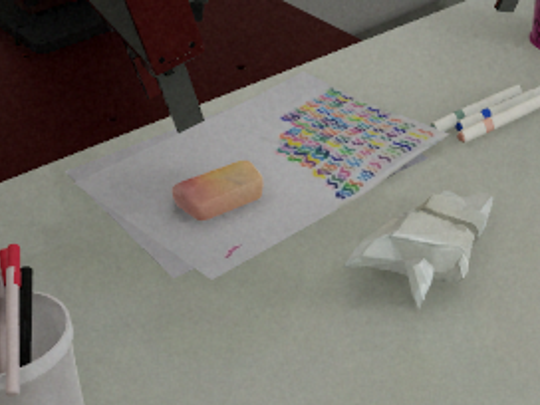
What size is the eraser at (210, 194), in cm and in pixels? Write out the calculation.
Actual size ≈ 8.2 cm
Edge pixels: (178, 206), (262, 176)
Size in pixels = √((262 - 178)² + (206 - 176)²) = 89 px
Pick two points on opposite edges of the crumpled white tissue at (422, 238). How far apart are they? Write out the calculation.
Actual size ≈ 6.7 cm
Edge pixels: (405, 213), (451, 281)
Size in pixels = √((451 - 405)² + (281 - 213)²) = 82 px
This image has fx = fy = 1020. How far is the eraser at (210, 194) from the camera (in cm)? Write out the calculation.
Distance from the camera = focal length × actual size / size in pixels = 1020 × 8.2 / 89 = 94.0 cm
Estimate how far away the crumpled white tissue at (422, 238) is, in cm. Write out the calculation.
Distance from the camera = focal length × actual size / size in pixels = 1020 × 6.7 / 82 = 83.3 cm
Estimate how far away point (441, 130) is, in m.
1.04
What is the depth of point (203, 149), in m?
1.03
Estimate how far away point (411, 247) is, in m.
0.81
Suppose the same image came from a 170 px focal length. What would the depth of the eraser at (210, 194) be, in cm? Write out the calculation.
Distance from the camera = focal length × actual size / size in pixels = 170 × 8.2 / 89 = 15.7 cm
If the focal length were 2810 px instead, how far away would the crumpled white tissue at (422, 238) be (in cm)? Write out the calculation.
Distance from the camera = focal length × actual size / size in pixels = 2810 × 6.7 / 82 = 229.6 cm
